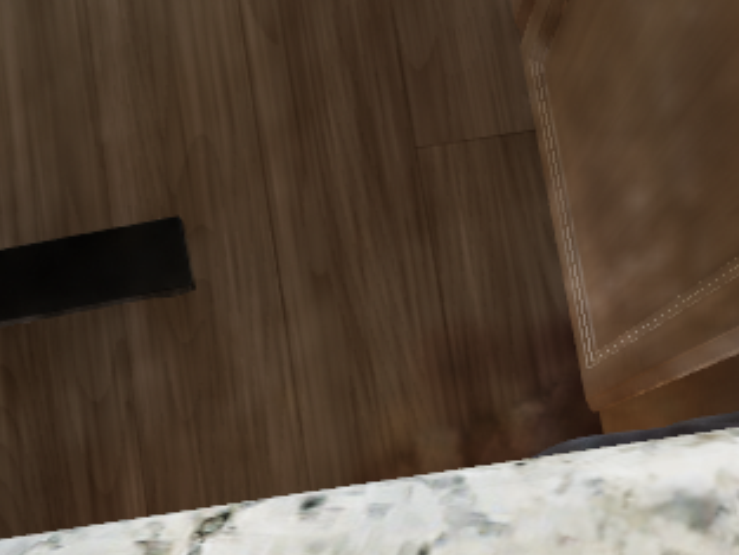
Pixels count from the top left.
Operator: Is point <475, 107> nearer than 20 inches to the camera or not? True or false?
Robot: False.
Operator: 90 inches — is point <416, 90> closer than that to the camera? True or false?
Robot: True.
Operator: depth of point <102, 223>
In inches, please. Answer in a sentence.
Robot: The camera is separated from point <102, 223> by 44.4 inches.
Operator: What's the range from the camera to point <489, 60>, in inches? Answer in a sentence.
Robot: Looking through the camera, point <489, 60> is about 46.6 inches away.
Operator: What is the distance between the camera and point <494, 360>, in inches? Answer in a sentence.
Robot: Point <494, 360> has a depth from the camera of 42.9 inches.
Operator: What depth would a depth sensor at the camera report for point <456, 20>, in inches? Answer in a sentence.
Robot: From where the picture was taken, point <456, 20> is about 47.2 inches away.
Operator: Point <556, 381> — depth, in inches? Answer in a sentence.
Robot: In camera coordinates, point <556, 381> has a depth of 42.6 inches.
